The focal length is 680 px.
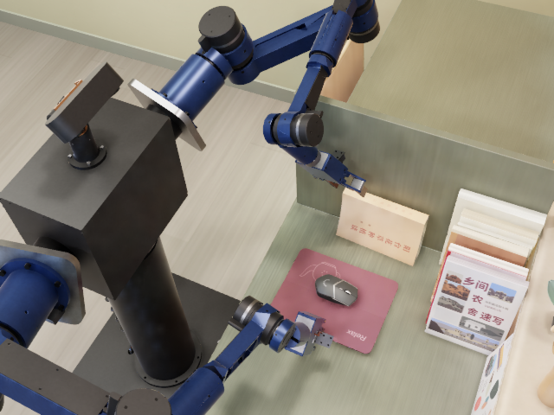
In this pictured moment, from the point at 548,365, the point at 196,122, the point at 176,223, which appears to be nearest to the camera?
the point at 548,365

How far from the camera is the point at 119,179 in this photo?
1.195m

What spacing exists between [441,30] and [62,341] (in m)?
1.669

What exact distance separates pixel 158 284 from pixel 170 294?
0.088 m

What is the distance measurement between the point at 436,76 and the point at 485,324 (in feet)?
2.907

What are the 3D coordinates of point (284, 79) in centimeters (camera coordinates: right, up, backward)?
(3.2, 56.1, -295.2)

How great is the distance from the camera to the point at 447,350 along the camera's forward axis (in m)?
1.526

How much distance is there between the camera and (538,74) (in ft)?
6.698

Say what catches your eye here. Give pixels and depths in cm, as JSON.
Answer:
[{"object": "thin cream book", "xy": [466, 226], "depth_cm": 146.5}, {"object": "white photo cover book", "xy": [473, 307], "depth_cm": 144.2}, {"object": "red spine book", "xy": [483, 259], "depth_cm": 138.7}, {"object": "dark grey computer mouse", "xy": [332, 284], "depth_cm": 160.1}, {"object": "beige book", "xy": [364, 220], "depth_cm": 166.0}]

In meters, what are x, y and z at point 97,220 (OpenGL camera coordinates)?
(-0.310, -0.022, -1.167)

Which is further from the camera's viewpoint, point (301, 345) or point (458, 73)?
point (458, 73)

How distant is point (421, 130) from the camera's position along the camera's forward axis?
4.600ft

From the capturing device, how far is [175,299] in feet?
5.371

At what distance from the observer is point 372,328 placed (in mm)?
1559

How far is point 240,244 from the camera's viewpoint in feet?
8.522

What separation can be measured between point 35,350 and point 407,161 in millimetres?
1556

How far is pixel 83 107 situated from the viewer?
3.510 feet

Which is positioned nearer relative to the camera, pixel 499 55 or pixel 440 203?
pixel 440 203
